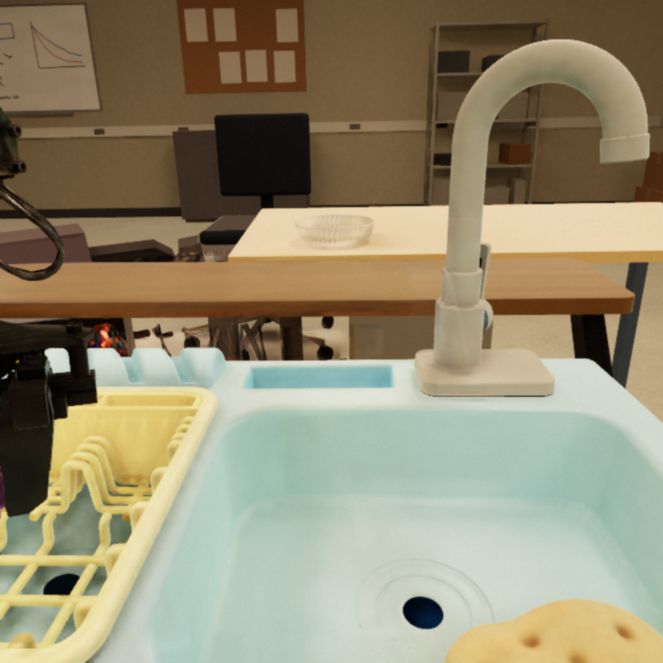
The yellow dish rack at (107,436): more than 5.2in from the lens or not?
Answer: yes
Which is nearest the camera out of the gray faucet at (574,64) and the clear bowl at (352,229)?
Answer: the gray faucet
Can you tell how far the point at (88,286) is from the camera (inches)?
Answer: 20.2in
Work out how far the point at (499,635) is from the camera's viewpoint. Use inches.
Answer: 8.1in
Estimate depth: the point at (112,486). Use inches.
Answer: 12.0in
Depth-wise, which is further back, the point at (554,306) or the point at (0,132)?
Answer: the point at (554,306)
